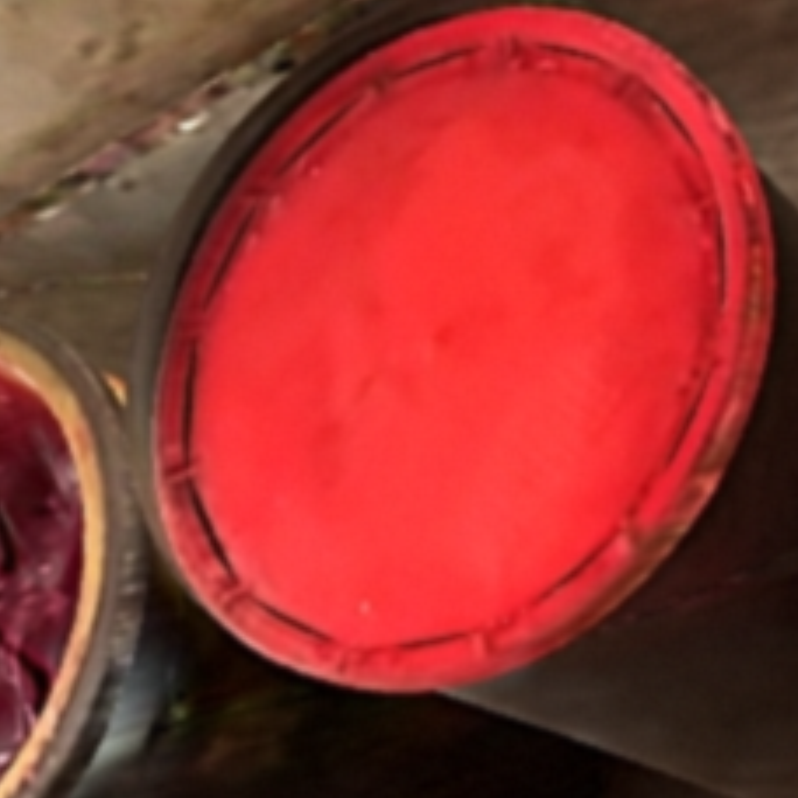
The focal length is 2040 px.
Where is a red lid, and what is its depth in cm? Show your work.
Pixel: (505, 386)
Opposite edges: (304, 671), (626, 28)
Size in pixels = sqrt((626 - 304)^2 + (671 - 28)^2) = 719 px
Physical size ≈ 10.3 cm
Distance from the camera = focal length * physical size / size in pixels = 2040 * 10.3 / 719 = 29.2 cm
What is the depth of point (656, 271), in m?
0.28
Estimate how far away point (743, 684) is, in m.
0.34
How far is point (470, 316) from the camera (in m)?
0.30
